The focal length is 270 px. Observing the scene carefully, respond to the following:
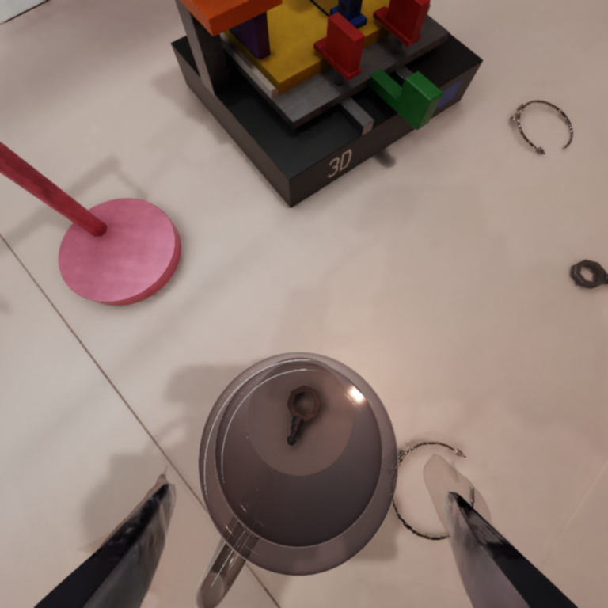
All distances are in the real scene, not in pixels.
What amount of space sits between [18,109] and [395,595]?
0.473 metres

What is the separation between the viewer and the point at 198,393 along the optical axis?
0.182 meters

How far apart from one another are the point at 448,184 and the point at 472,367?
0.498ft

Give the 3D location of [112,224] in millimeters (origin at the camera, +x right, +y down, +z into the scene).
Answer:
(-144, -60, 202)

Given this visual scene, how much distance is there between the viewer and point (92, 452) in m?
0.172

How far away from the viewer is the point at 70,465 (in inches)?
6.68

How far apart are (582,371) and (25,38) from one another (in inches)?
22.55

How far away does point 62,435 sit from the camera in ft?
0.571

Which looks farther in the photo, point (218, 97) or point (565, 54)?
point (565, 54)

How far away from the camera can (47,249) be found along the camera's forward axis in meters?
0.208

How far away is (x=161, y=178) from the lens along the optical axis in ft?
0.744

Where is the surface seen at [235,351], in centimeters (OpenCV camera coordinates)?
(-4.8, 3.4, 18.9)

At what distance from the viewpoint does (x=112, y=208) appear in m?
0.206

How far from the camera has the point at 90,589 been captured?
59mm

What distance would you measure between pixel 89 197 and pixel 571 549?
1.359 feet

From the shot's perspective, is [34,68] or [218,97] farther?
[34,68]

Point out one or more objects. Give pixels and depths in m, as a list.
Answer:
- open jewellery ring [538, 150]: 0.234 m
- smoky glass mug [284, 482]: 0.084 m
- earring stand [121, 250]: 0.196 m
- toy printer [290, 148]: 0.194 m

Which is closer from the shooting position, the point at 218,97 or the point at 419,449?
the point at 419,449
